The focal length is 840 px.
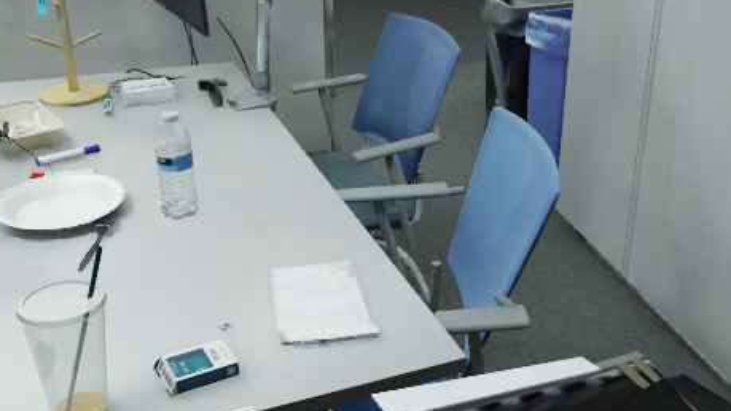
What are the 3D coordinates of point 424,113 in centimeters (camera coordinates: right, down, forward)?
(15.6, -24.2, 221.2)

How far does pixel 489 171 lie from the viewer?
1704mm

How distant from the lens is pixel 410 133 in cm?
228.3

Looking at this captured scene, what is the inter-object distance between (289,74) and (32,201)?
1610mm

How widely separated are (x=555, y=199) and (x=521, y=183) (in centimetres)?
20.1

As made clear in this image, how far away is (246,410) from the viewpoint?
109.8cm

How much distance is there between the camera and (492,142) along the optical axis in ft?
5.601

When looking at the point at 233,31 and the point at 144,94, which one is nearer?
the point at 144,94

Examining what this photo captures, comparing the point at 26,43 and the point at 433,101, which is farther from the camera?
the point at 26,43

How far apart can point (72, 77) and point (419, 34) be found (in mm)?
911

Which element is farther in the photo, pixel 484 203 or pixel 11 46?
pixel 11 46

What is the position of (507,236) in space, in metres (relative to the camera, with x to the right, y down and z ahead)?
(0.262, 0.057, 1.536)

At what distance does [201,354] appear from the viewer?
3.836 ft

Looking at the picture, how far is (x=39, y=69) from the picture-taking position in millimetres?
2842

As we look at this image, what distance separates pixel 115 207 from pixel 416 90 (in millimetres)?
1000

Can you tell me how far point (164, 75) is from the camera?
7.576ft

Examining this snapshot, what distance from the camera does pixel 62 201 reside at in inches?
64.64
